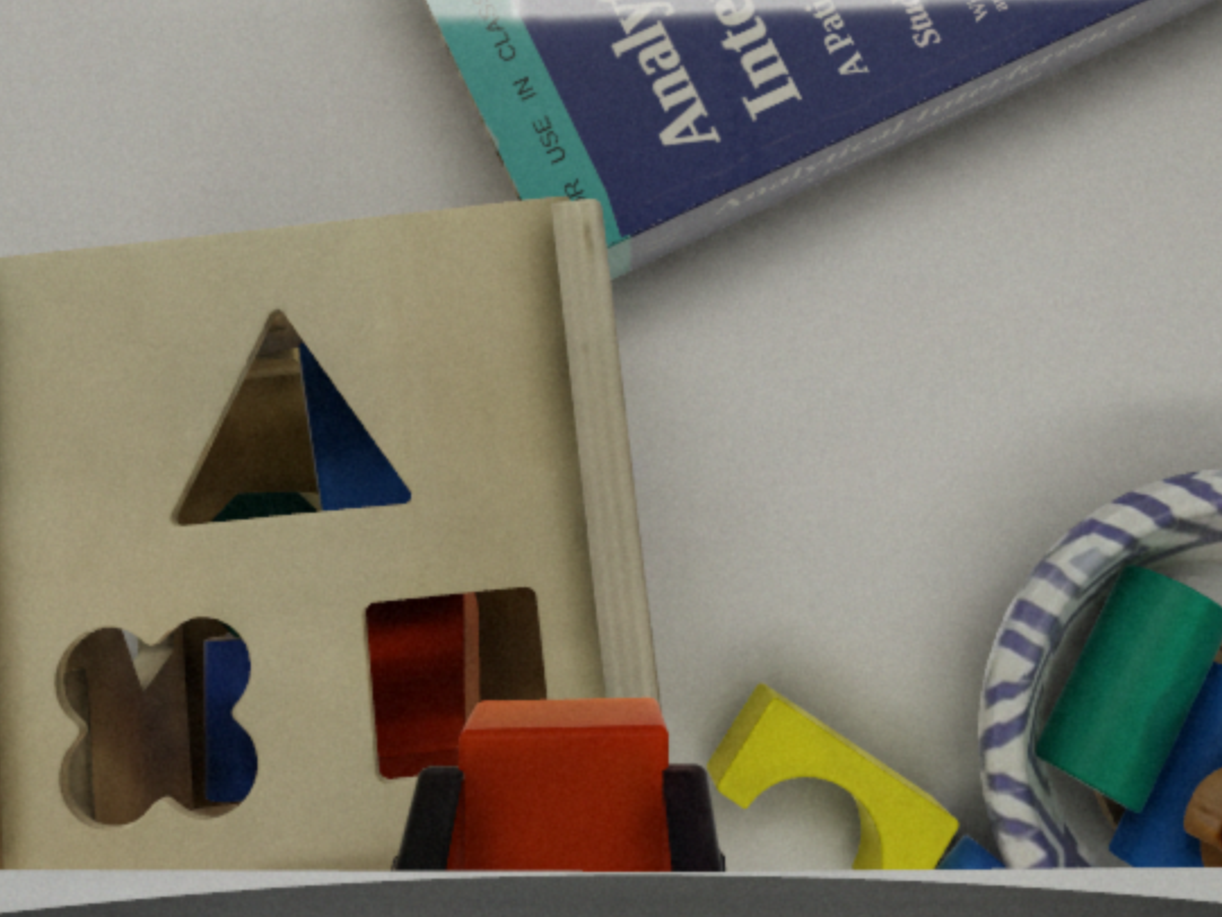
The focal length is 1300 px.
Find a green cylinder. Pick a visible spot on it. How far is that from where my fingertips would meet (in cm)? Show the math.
Where the fingertips would meet: pixel (562, 821), depth ≈ 18.8 cm
Green cylinder: pixel (1110, 683), depth ≈ 34.9 cm
Forward = object depth − fingertip depth = 34.9 − 18.8 = 16.1 cm
Right of the fingertips ≈ 14.3 cm
Down from the fingertips ≈ 2.4 cm
Total distance = √(forward² + right² + down²) = √(16.1² + 14.3² + 2.4²) = 21.7 cm
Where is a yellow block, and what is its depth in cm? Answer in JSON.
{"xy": [789, 730], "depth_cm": 35.2}
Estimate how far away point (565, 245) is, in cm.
25.8
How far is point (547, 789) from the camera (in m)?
0.182
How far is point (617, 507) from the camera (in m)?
0.250
